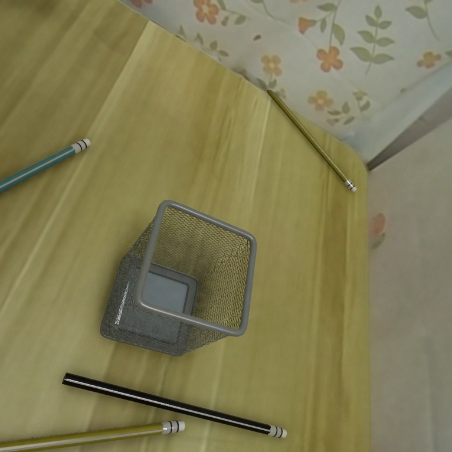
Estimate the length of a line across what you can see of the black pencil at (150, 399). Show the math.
True size ≈ 18.1 cm
Endpoints: (63, 378), (286, 433)
Size in the image = √((286 - 63)² + (433 - 378)²) = 230 px
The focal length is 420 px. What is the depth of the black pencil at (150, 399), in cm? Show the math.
Depth = focal length × true size / size in the image = 420 × 18.1 / 230 = 33.1 cm
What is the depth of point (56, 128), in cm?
35.9
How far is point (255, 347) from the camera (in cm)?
37.8
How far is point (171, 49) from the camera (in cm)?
47.7
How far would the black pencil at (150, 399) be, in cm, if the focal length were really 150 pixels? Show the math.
Depth = focal length × true size / size in the image = 150 × 18.1 / 230 = 11.8 cm
